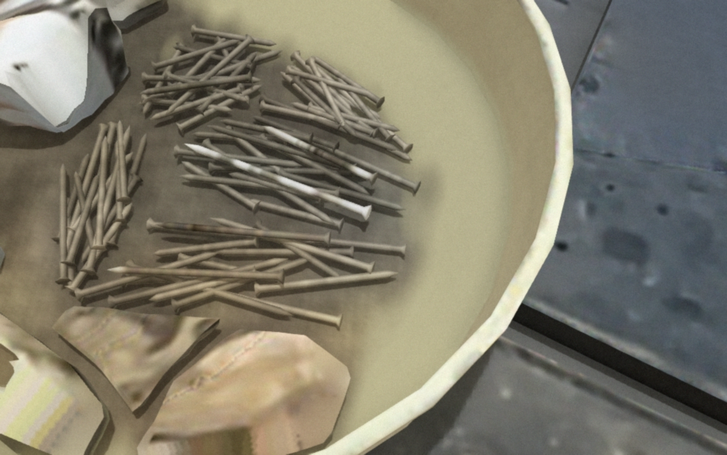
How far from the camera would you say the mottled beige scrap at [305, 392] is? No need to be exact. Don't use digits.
twenty centimetres

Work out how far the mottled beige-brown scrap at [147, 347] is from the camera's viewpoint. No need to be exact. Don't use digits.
twenty centimetres

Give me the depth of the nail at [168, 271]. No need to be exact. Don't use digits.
twenty-one centimetres

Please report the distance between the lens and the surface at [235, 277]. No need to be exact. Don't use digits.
twenty-one centimetres

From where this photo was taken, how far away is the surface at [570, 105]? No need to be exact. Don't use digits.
nineteen centimetres

